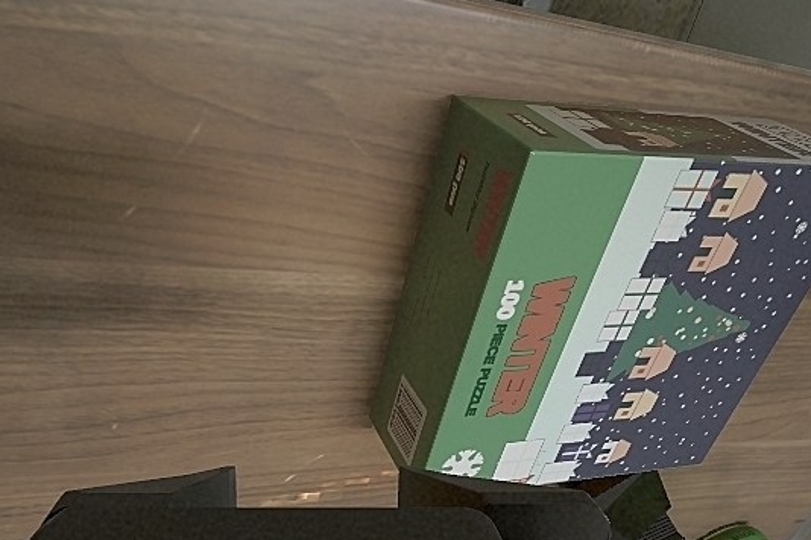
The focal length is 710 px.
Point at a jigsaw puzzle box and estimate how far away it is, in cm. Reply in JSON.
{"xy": [643, 258], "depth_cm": 25.8}
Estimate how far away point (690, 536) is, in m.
0.50
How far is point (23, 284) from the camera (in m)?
0.26
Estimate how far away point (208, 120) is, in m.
0.24
